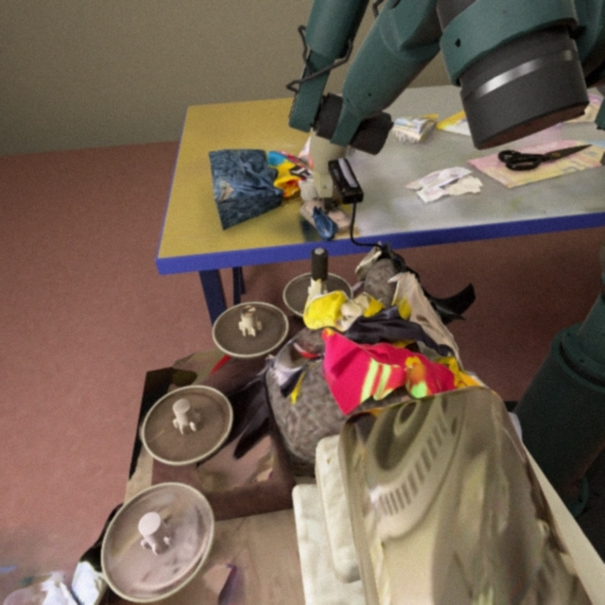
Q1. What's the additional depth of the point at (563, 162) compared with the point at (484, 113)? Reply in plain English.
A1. My estimate is 73.1 cm.

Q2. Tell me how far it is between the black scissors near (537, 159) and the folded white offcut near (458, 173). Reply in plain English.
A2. Approximately 21.4 cm.

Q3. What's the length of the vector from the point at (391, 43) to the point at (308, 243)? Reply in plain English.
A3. roughly 44.6 cm

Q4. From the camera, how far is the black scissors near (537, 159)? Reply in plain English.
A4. 100.6 cm, roughly.

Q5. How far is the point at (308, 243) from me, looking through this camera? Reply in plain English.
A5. Looks like 81.0 cm.

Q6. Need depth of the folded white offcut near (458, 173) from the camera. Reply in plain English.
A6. Somewhere near 96.2 cm.

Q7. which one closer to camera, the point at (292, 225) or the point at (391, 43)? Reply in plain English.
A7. That would be the point at (391, 43).

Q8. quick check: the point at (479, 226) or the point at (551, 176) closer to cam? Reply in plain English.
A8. The point at (479, 226) is closer to the camera.

